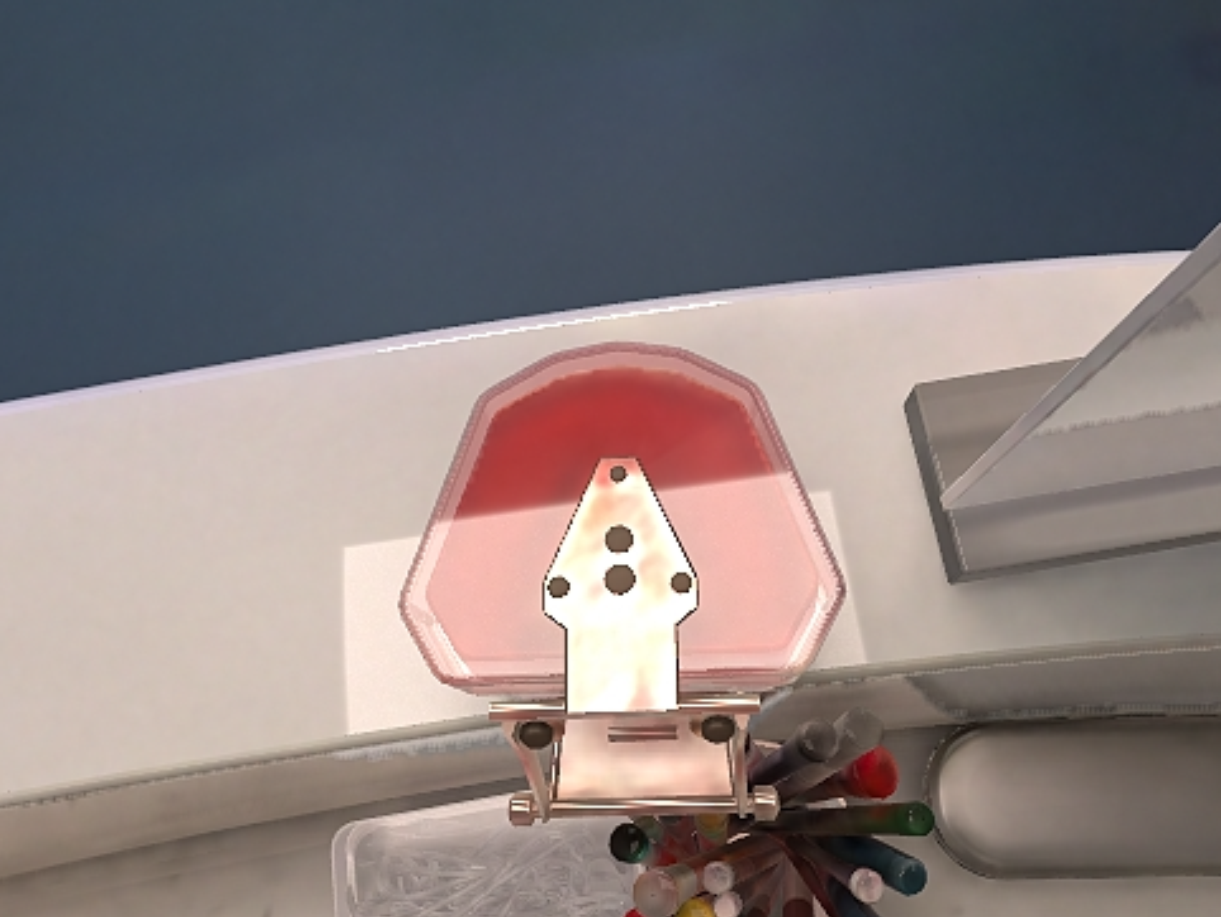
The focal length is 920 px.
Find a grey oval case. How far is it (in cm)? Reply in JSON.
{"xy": [1184, 801], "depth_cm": 37.0}
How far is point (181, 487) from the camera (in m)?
0.238
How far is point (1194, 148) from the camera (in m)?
1.378
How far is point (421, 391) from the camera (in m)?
0.244
